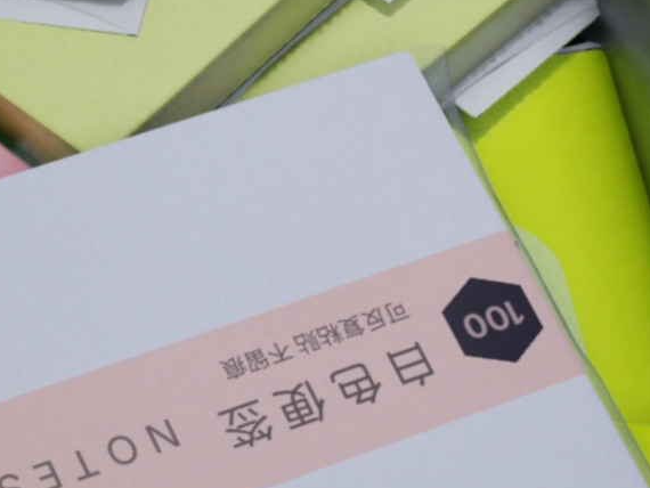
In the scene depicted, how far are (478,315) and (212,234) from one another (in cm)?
3.4

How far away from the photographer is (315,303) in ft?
1.57

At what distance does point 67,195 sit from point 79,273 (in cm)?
1.1

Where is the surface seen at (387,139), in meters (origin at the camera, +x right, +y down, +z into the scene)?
(0.008, -0.013, 0.492)

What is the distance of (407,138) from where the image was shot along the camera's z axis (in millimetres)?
493

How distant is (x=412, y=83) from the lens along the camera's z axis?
1.631 feet

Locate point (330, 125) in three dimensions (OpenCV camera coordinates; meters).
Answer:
(0.001, -0.015, 0.492)

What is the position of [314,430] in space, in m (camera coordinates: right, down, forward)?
(-0.001, 0.022, 0.470)

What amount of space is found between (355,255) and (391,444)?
0.03 metres

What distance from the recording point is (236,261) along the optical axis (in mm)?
480

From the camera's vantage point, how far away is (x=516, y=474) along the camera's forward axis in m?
0.47

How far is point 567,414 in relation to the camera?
478 mm

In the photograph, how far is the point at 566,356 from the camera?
1.580 ft

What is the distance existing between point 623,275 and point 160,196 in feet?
0.22

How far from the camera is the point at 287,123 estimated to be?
0.49 m

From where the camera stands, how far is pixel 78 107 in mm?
494

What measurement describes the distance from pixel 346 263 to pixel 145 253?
0.03 m

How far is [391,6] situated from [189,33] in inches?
1.23
